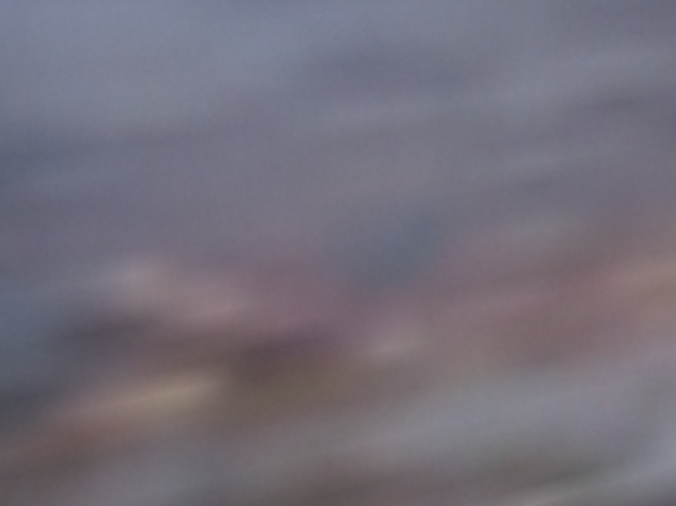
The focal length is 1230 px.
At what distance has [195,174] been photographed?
456mm

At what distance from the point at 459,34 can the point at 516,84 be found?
33 millimetres

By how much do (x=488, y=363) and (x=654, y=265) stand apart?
0.298ft

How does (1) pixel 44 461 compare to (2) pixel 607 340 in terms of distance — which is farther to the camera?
(2) pixel 607 340

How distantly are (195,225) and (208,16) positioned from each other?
7.6 centimetres

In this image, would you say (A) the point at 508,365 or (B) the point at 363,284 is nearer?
(B) the point at 363,284

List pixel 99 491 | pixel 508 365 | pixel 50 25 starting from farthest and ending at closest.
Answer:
pixel 508 365 → pixel 99 491 → pixel 50 25

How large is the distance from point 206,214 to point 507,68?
137mm

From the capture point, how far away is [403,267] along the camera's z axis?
0.497 meters

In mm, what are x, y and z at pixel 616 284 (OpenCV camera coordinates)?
(122, 14, 541)

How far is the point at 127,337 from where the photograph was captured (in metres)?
0.456

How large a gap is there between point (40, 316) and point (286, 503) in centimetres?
12.7

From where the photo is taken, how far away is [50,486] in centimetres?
45.5

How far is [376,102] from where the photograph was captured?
48.0 centimetres

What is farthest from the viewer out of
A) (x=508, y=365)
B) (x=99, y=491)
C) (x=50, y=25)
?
(x=508, y=365)

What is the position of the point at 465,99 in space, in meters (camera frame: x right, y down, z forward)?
(0.051, -0.061, 0.495)

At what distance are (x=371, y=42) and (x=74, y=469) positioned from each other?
19.6 centimetres

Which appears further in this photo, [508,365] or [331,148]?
[508,365]

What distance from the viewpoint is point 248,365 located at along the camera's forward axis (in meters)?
0.478

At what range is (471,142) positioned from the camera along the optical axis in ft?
1.638

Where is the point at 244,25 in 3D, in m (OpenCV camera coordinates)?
(-0.034, -0.083, 0.453)

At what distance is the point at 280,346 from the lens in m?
0.482

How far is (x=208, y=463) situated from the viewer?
47.8 cm
